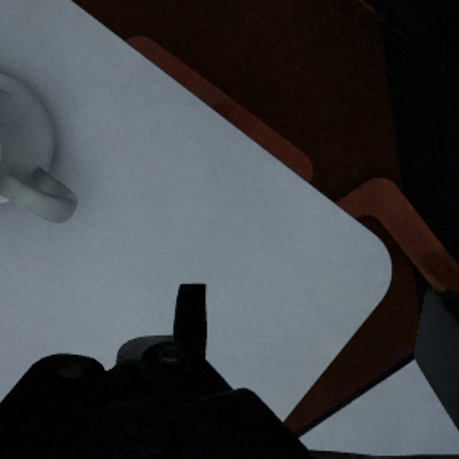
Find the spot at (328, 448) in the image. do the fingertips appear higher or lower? higher
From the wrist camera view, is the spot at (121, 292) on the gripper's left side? yep
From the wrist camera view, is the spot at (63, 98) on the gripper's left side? yep
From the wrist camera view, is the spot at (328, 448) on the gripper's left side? nope
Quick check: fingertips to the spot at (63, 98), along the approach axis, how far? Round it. 35 cm
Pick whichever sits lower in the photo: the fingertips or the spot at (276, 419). the spot at (276, 419)
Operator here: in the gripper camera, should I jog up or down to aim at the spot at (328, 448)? down
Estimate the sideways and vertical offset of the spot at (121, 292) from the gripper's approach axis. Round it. left: 10 cm; down: 14 cm
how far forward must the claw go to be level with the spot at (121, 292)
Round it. 32 cm
